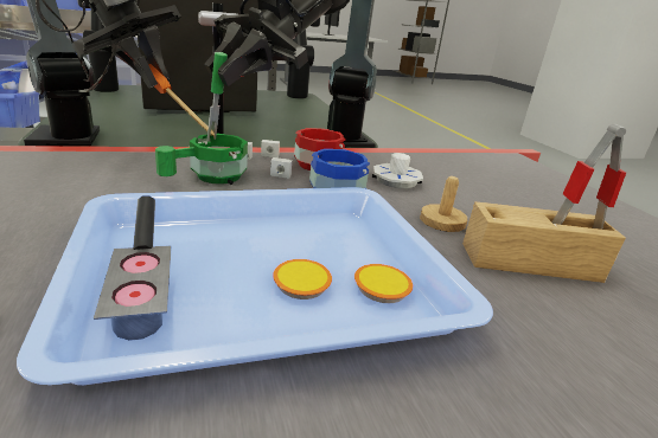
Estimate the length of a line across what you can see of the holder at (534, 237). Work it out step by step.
Real size ≈ 7.4 cm
Opposite edges: (540, 274), (547, 209)
Apparent size = sqrt((547 - 540)^2 + (274 - 209)^2) = 65 px
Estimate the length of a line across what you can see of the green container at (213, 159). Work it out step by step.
Real size ≈ 12.4 cm
Opposite edges: (155, 155), (246, 160)
Apparent size = sqrt((246 - 155)^2 + (160 - 155)^2) = 91 px
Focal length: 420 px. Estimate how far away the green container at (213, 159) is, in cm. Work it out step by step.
Distance = focal length * real size / apparent size = 420 * 12.4 / 91 = 57.2 cm
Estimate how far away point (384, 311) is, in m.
0.37
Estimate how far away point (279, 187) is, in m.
0.60
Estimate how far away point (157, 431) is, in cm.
24.9
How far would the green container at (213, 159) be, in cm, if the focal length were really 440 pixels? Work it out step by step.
Distance = focal length * real size / apparent size = 440 * 12.4 / 91 = 60.0 cm
